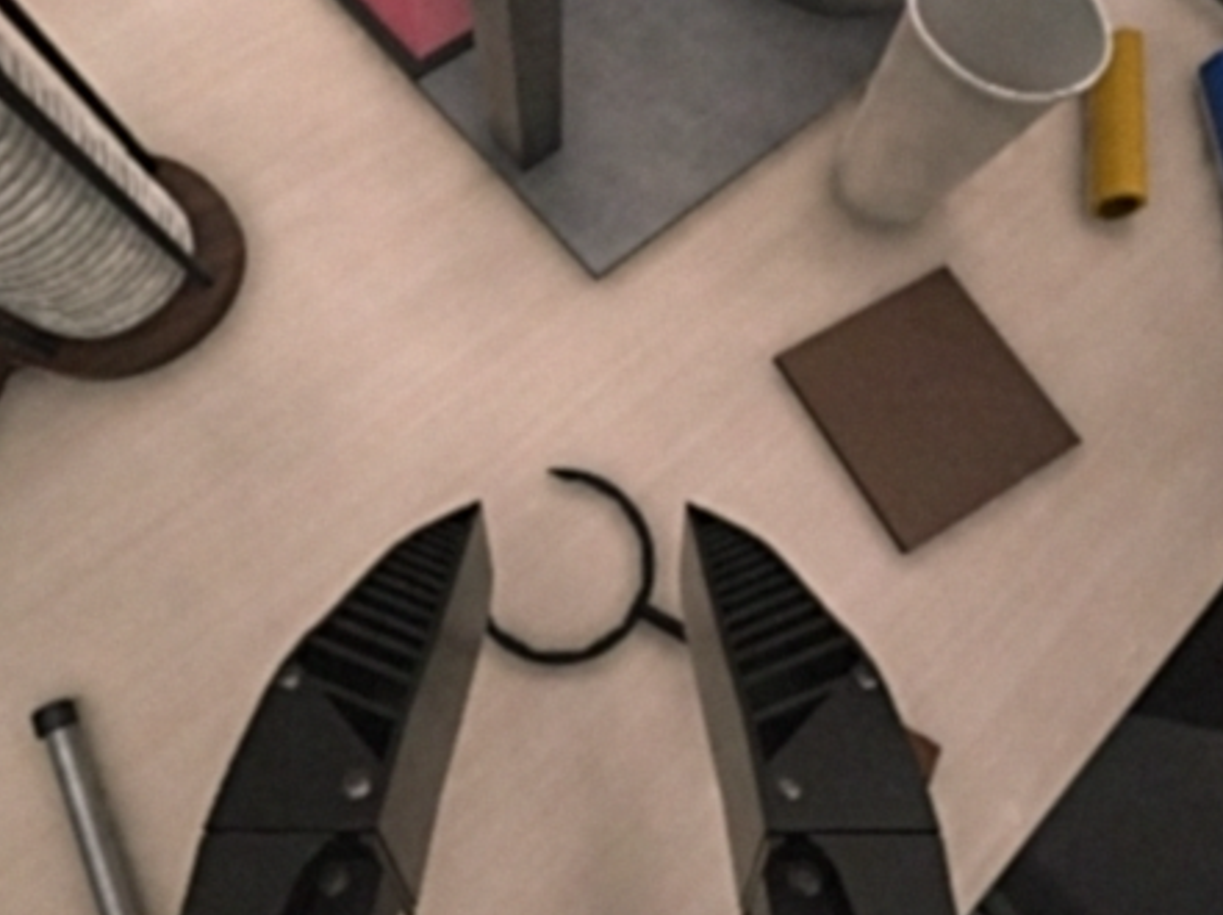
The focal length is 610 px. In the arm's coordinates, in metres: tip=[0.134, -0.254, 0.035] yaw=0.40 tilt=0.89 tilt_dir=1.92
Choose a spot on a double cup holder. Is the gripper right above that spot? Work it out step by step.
Double cup holder: at (12, 339)
Where the gripper would land: (575, 565)
Error right in the picture ≈ -0.213 m
Error up in the picture ≈ 0.080 m
Picture right, in the arm's axes = (cos(yaw), sin(yaw)) = (cos(0.40), sin(0.40)) = (0.921, 0.389)
Picture up, in the arm's axes = (-sin(yaw), cos(yaw)) = (-0.389, 0.921)
Move = error right × picture right + error up × picture up = -0.213 × (0.921, 0.389) + 0.080 × (-0.389, 0.921) = (-0.227, -0.009) m
New position = tip + move = (0.134, -0.254) + (-0.227, -0.009) = (-0.093, -0.263) m
Distance to move = √((-0.227)² + (-0.009)²) = 0.227 m
Lined up (within 0.02 m)? 0.227 ≥ 0.02, so no
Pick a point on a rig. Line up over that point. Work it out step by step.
Rig: at (644, 62)
Where the gripper would land: (575, 565)
Error right in the picture ≈ 0.031 m
Error up in the picture ≈ 0.252 m
Picture right, in the arm's axes = (cos(yaw), sin(yaw)) = (cos(0.40), sin(0.40)) = (0.921, 0.389)
Picture up, in the arm's axes = (-sin(yaw), cos(yaw)) = (-0.389, 0.921)
Move = error right × picture right + error up × picture up = 0.031 × (0.921, 0.389) + 0.252 × (-0.389, 0.921) = (-0.069, 0.244) m
New position = tip + move = (0.134, -0.254) + (-0.069, 0.244) = (0.065, -0.010) m
Distance to move = √((-0.069)² + 0.244²) = 0.254 m
Lined up before the move (within 0.02 m)? 0.254 ≥ 0.02, so no
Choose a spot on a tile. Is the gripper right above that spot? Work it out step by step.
Tile: at (897, 392)
Where the gripper would land: (575, 565)
Error right in the picture ≈ 0.141 m
Error up in the picture ≈ 0.075 m
Picture right, in the arm's axes = (cos(yaw), sin(yaw)) = (cos(0.40), sin(0.40)) = (0.921, 0.389)
Picture up, in the arm's axes = (-sin(yaw), cos(yaw)) = (-0.389, 0.921)
Move = error right × picture right + error up × picture up = 0.141 × (0.921, 0.389) + 0.075 × (-0.389, 0.921) = (0.101, 0.124) m
New position = tip + move = (0.134, -0.254) + (0.101, 0.124) = (0.235, -0.130) m
Distance to move = √(0.101² + 0.124²) = 0.160 m
Lined up (within 0.02 m)? 0.160 ≥ 0.02, so no
